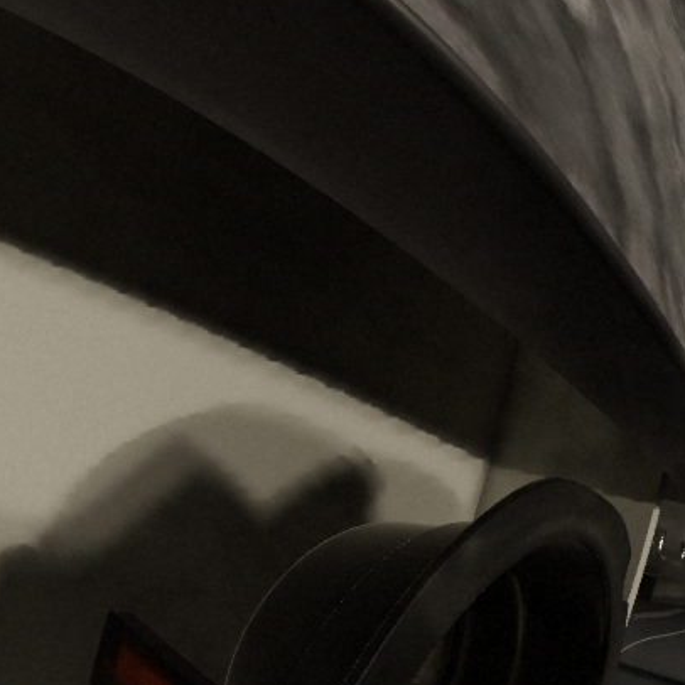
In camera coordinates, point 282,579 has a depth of 19.1 cm.
